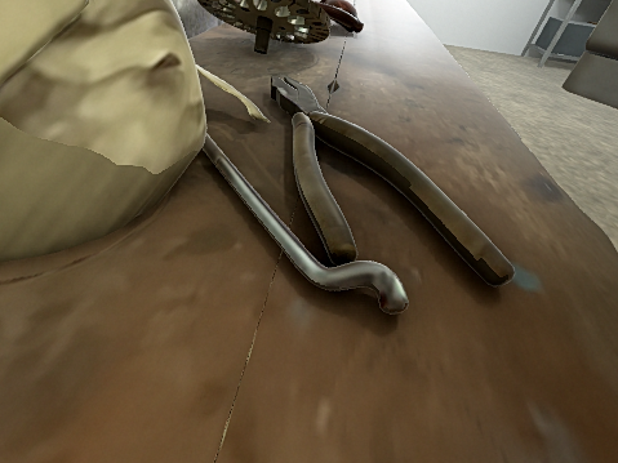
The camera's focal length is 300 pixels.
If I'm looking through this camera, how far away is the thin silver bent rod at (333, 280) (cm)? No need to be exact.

10 centimetres

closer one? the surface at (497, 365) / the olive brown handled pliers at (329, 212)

the surface at (497, 365)

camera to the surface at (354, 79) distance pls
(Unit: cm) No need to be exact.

30 centimetres

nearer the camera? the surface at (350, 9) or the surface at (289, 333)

the surface at (289, 333)

